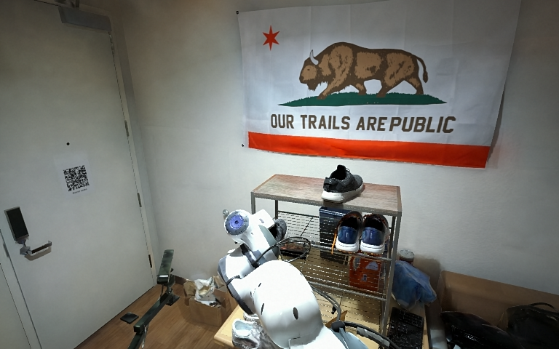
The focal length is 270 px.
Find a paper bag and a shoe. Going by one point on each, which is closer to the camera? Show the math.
Paper bag: at (215, 313), depth ≈ 216.6 cm
Shoe: at (337, 189), depth ≈ 106.3 cm
Depths: 106.3 < 216.6
Closer: shoe
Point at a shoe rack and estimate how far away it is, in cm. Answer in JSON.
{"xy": [301, 186], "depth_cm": 128.7}
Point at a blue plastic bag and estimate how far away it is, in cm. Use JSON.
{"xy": [402, 292], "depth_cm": 140.6}
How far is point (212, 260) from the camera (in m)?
2.438
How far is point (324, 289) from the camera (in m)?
1.523
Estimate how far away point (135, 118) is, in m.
2.324
